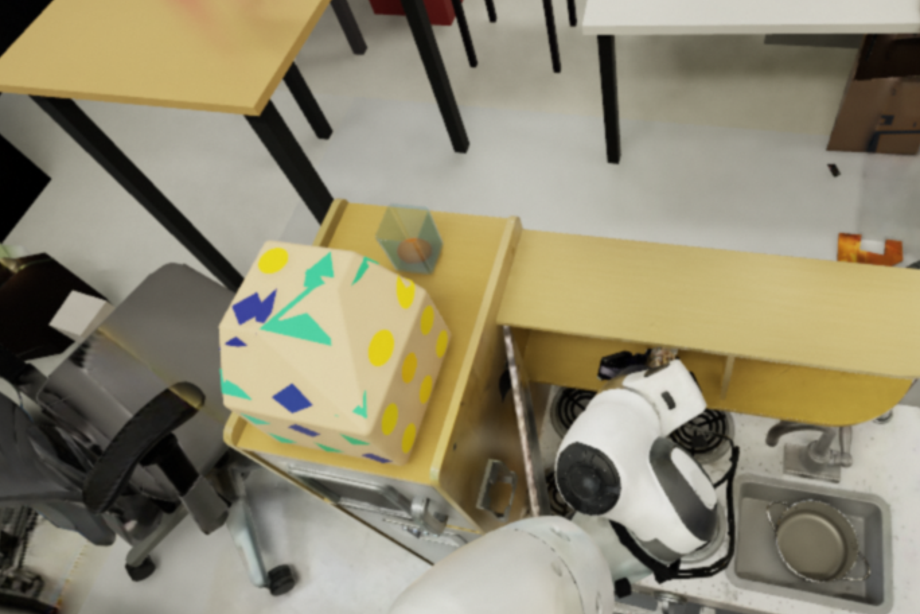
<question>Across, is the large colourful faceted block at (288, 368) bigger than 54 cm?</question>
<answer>nope</answer>
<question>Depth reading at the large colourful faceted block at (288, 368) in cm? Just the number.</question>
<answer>68.2</answer>
